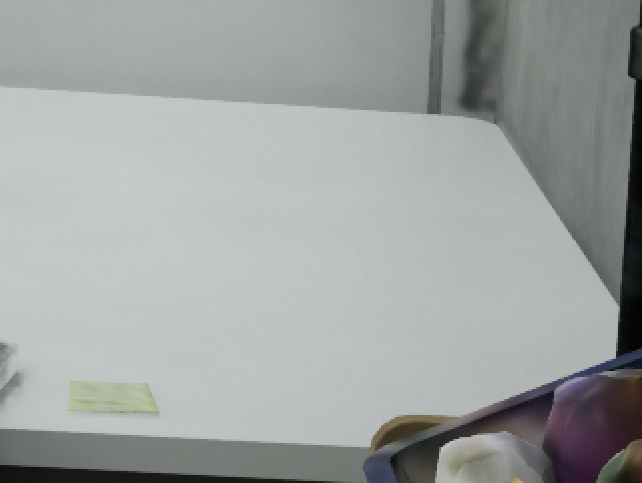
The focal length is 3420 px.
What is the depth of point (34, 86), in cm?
360.4
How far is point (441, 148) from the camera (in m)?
3.474
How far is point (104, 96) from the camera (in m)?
3.589
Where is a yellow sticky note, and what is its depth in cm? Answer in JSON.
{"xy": [132, 400], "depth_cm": 251.8}
